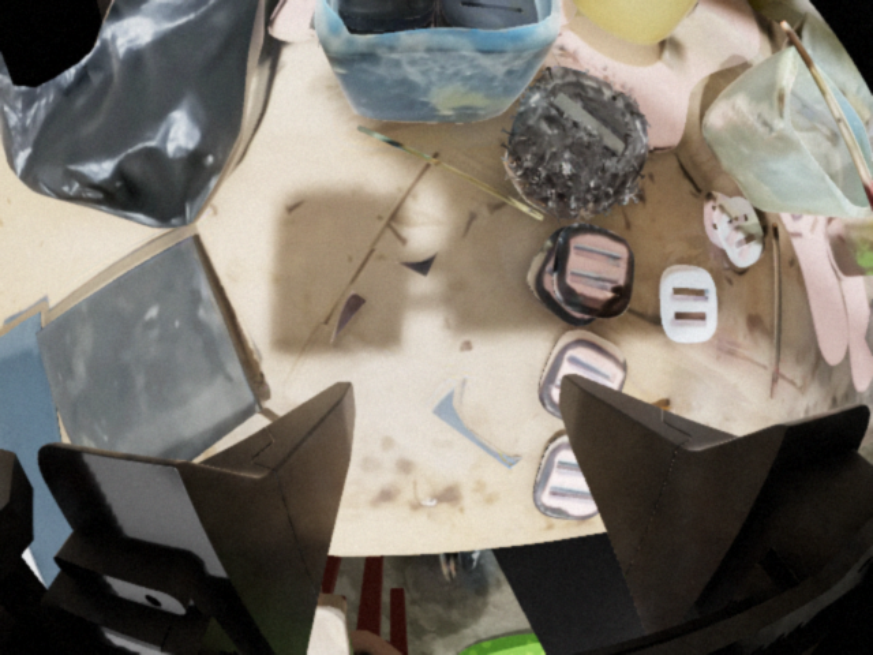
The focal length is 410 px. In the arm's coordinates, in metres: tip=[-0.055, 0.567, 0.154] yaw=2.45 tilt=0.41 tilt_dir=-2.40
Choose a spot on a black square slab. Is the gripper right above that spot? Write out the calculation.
Black square slab: pixel (161, 371)
Spot straight below the gripper: (433, 378)
Error right in the picture ≈ -0.131 m
Error up in the picture ≈ 0.005 m
Picture right, in the arm's axes = (cos(yaw), sin(yaw)) = (cos(2.45), sin(2.45)) = (-0.770, 0.638)
Picture up, in the arm's axes = (-sin(yaw), cos(yaw)) = (-0.638, -0.770)
Move = error right × picture right + error up × picture up = -0.131 × (-0.770, 0.638) + 0.005 × (-0.638, -0.770) = (0.098, -0.087) m
Target = tip + move = (-0.055, 0.567) + (0.098, -0.087) = (0.043, 0.480) m
Distance to move = √(0.098² + (-0.087)²) = 0.131 m
Lined up (within 0.02 m)? 0.131 ≥ 0.02, so no
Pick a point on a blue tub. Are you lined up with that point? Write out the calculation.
Blue tub: pixel (422, 75)
Spot straight below the gripper: (433, 378)
Error right in the picture ≈ -0.006 m
Error up in the picture ≈ 0.125 m
Picture right, in the arm's axes = (cos(yaw), sin(yaw)) = (cos(2.45), sin(2.45)) = (-0.770, 0.638)
Picture up, in the arm's axes = (-sin(yaw), cos(yaw)) = (-0.638, -0.770)
Move = error right × picture right + error up × picture up = -0.006 × (-0.770, 0.638) + 0.125 × (-0.638, -0.770) = (-0.075, -0.100) m
Target = tip + move = (-0.055, 0.567) + (-0.075, -0.100) = (-0.130, 0.467) m
Distance to move = √((-0.075)² + (-0.100)²) = 0.125 m
Lined up (within 0.02 m)? 0.125 ≥ 0.02, so no
